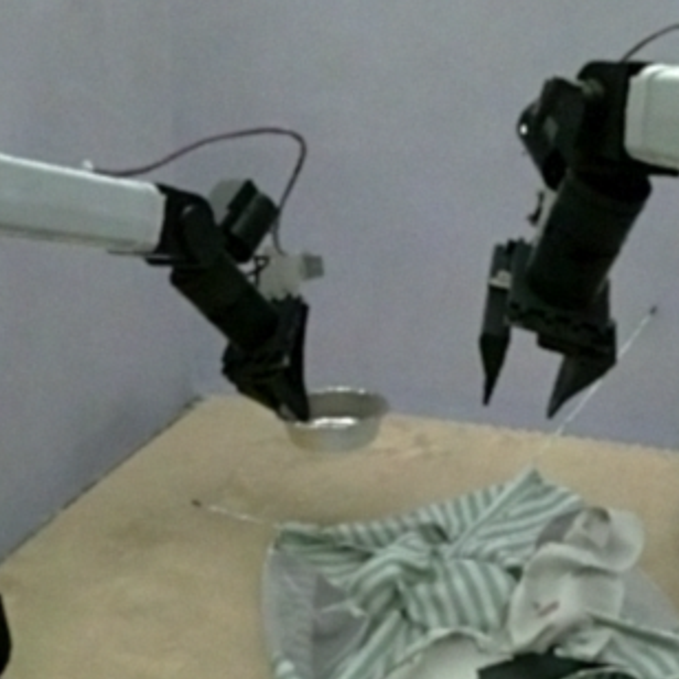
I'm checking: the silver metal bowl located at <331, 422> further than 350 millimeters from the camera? yes
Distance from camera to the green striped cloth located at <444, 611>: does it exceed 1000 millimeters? no
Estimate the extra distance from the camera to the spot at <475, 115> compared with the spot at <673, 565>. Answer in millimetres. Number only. 261
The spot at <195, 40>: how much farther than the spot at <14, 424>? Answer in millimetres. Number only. 180
